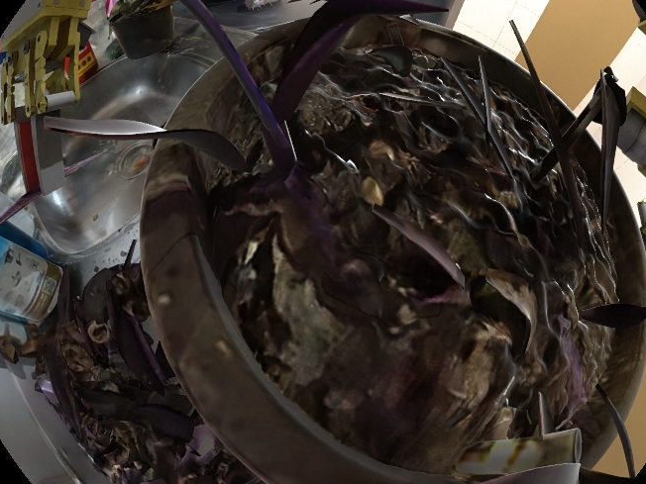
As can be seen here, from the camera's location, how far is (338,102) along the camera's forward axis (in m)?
0.106

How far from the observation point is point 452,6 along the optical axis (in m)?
0.310

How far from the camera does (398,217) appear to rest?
0.066 meters

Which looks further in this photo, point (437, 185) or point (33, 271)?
point (33, 271)

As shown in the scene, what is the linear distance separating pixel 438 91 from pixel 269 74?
93 millimetres

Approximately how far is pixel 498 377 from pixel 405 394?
0.098ft

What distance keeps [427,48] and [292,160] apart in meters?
0.148

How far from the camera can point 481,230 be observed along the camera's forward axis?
0.089m

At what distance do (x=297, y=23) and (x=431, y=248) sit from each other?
5.21 inches

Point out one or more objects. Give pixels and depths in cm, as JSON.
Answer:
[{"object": "soil", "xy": [247, 183], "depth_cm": 8.8}]

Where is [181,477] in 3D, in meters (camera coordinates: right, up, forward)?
(-0.096, -0.158, 0.111)

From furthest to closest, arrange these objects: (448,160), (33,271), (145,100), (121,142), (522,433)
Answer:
(145,100) → (121,142) → (33,271) → (448,160) → (522,433)

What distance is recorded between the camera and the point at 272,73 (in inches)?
4.40

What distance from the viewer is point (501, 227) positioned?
0.306 ft

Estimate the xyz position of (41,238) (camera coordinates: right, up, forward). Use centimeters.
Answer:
(-35.1, 0.3, 19.8)

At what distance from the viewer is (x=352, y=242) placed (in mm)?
82

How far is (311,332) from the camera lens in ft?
0.213

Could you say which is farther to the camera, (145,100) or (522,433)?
(145,100)
